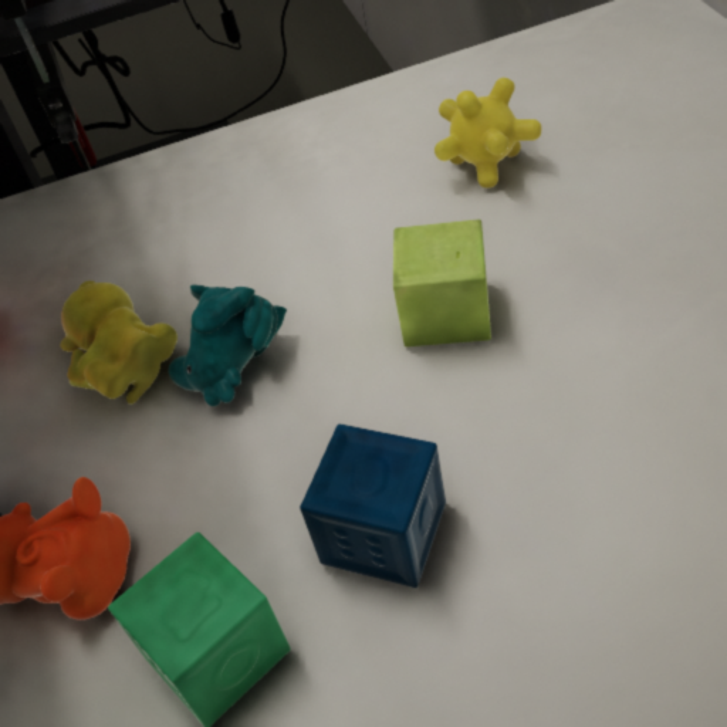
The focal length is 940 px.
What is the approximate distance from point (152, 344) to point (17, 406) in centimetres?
10.2

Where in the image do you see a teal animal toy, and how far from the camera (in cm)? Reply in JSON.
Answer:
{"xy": [225, 324], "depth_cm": 56.5}

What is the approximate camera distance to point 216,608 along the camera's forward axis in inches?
16.80

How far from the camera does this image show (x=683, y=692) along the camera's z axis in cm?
42.3

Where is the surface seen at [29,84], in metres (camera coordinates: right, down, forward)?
(-0.538, -0.449, 1.517)

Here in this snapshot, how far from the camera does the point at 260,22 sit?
7.234 ft

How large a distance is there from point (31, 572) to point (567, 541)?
273mm

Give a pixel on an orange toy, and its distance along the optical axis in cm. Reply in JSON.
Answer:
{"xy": [83, 564], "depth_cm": 47.7}

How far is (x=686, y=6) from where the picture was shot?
2.647 ft

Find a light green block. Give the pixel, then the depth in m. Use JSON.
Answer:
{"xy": [423, 273], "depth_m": 0.555}

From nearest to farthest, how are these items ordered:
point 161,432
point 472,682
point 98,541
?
point 472,682
point 98,541
point 161,432

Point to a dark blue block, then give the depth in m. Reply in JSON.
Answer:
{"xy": [354, 520], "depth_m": 0.446}

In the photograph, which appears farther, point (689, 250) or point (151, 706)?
point (689, 250)

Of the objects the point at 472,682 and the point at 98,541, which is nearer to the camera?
the point at 472,682

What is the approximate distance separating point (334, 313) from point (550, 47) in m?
0.341

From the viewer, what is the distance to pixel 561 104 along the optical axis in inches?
29.11

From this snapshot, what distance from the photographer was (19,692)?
474mm

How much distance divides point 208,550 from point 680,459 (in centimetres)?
25.3

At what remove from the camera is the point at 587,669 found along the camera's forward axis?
0.436 m

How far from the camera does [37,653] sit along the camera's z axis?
1.597 ft

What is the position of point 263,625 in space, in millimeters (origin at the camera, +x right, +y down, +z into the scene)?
(-46, 121, 436)

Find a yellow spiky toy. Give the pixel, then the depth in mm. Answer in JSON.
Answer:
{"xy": [477, 141], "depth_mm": 657}
